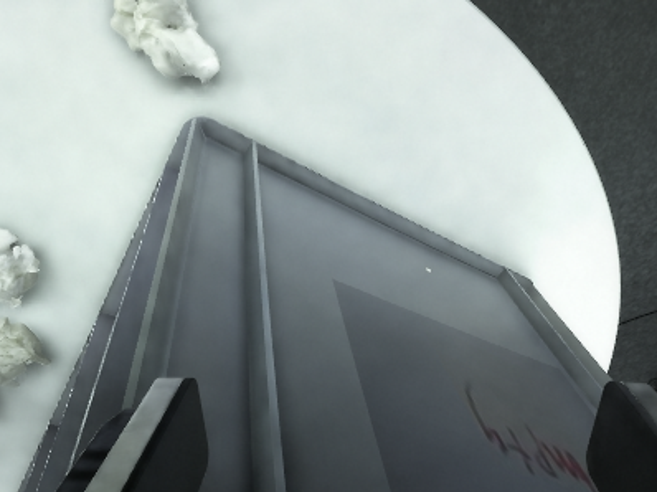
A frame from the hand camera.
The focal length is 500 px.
Forward distance along the gripper's pointing direction, fingertips to pixel column 113, row 28?
Answer: In the gripper's forward direction, the gap from the tips to pixel column 113, row 28 measures 29.2 centimetres.
Forward distance along the gripper's pointing direction, fingertips to pixel column 395, row 85?
Answer: In the gripper's forward direction, the gap from the tips to pixel column 395, row 85 measures 34.8 centimetres.
In the hand cam, gripper up or down to aim squarely at pixel column 395, row 85?
Answer: Pointing the TCP at pixel column 395, row 85 means moving it in the image up.
how far is pixel column 113, row 28 off the gripper centerline, left or right?
Answer: Compared with the fingertips, pixel column 113, row 28 sits off to the side by 17.6 centimetres to the left.
In this picture, pixel column 395, row 85 is left of the gripper or right?
Answer: In this image, pixel column 395, row 85 sits on the gripper's right.
Pixel column 113, row 28: how far above or below the gripper axis, as the wrist camera sees it?
Answer: In the wrist view, the vertical jog that puts the tool tip in line with pixel column 113, row 28 is 7.8 centimetres up.
